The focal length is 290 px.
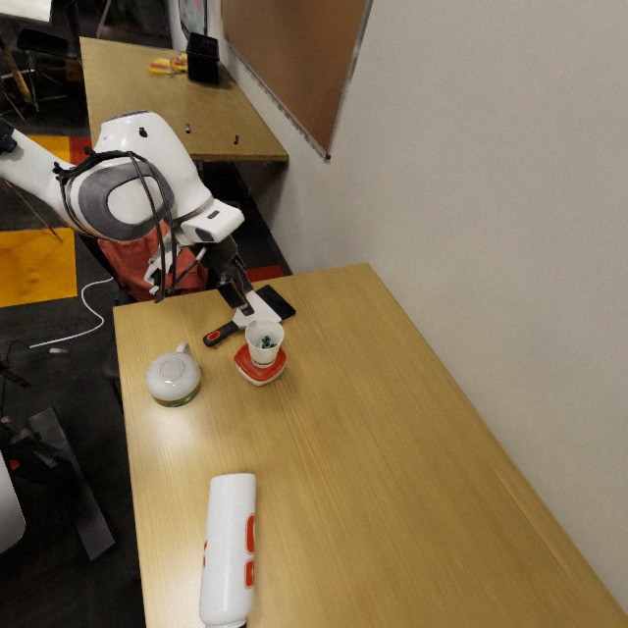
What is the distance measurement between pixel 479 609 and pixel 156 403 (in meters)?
0.829

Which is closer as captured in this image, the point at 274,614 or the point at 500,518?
the point at 274,614

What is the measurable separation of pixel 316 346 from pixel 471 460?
0.527 meters

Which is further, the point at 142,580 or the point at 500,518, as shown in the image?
the point at 500,518

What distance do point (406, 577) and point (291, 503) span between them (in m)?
0.278

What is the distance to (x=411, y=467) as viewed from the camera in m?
0.732

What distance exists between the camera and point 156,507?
57.5 centimetres

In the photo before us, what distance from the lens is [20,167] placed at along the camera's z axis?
0.364 m

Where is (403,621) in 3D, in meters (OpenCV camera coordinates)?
(0.175, 0.598, 0.555)

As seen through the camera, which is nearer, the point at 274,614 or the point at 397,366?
the point at 274,614

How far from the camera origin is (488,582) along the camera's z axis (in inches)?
24.53

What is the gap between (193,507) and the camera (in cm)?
58.8

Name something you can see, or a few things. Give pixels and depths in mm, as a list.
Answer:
- white cup (253, 334): 699 mm
- white bottle (225, 585): 465 mm
- white mug (165, 375): 647 mm
- red lid (281, 358): 746 mm

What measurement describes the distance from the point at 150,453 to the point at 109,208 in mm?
529

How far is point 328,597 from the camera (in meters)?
0.552

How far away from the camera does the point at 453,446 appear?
0.791m

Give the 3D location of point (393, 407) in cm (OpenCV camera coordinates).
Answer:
(23.0, 26.9, 82.1)

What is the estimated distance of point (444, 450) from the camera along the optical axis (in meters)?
0.778
